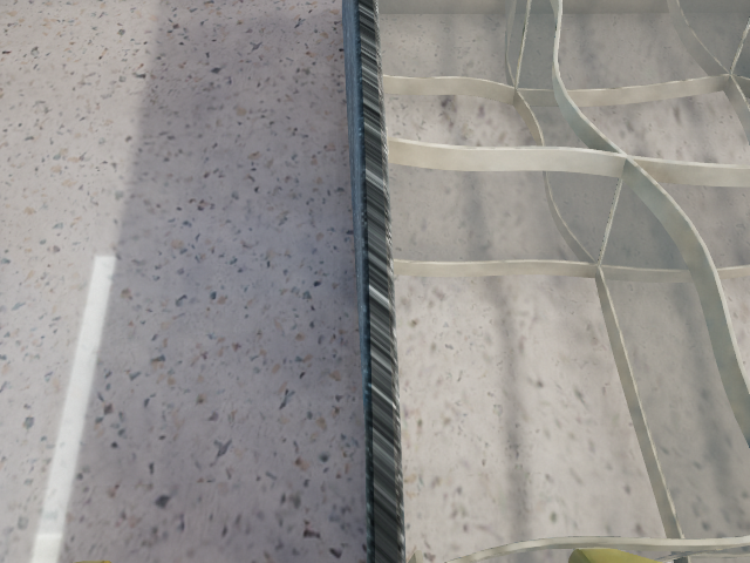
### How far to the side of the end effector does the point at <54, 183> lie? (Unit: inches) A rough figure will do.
4 inches left.

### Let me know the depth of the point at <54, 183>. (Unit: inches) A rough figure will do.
10 inches.

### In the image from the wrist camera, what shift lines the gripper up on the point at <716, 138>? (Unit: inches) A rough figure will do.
6 inches right, then 1 inch up.

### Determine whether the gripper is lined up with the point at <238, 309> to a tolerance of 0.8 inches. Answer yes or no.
No.

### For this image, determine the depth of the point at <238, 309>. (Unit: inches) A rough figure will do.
9 inches.

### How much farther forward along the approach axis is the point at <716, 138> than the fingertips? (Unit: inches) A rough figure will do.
7 inches.

